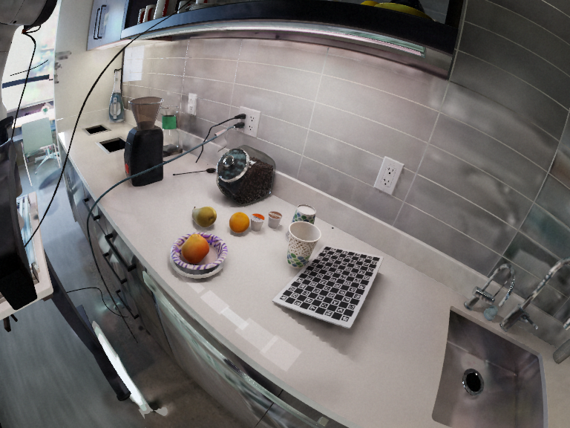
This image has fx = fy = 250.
What depth would a depth sensor at the camera report for the checkerboard at (328, 288)?
586 millimetres.
How far from the camera would you say the coffee grinder at (148, 151) is?
Close to 819 millimetres.
Judging from the image, how far is point (391, 53) from the drawer at (145, 298)?
Around 1165 millimetres.
